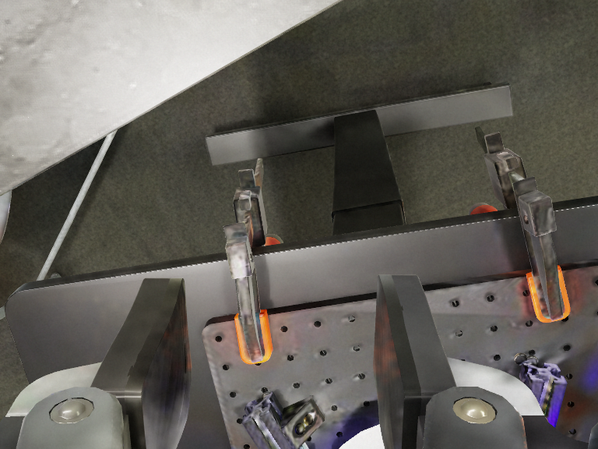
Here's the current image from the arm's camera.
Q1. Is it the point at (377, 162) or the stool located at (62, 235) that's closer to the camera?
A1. the point at (377, 162)

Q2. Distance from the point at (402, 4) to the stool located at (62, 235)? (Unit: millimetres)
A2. 831 millimetres

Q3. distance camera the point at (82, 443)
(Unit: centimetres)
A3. 8 centimetres

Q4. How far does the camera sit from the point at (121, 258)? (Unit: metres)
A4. 1.57 metres

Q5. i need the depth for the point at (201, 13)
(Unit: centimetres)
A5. 44 centimetres

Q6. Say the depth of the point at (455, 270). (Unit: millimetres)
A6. 499 millimetres

